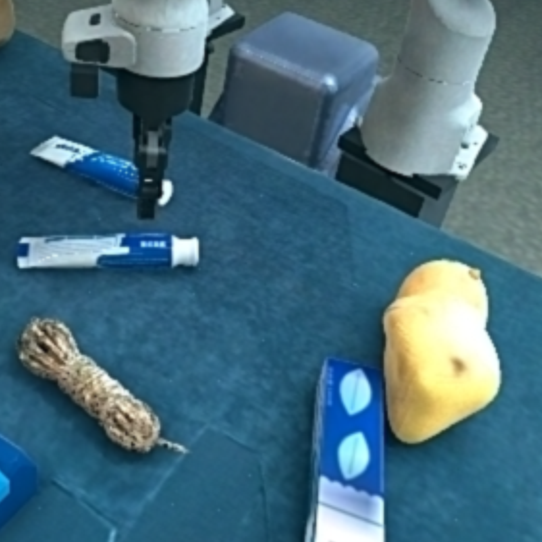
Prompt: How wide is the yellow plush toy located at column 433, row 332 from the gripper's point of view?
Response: About 10.3 cm

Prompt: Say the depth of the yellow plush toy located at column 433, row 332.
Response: About 75.3 cm

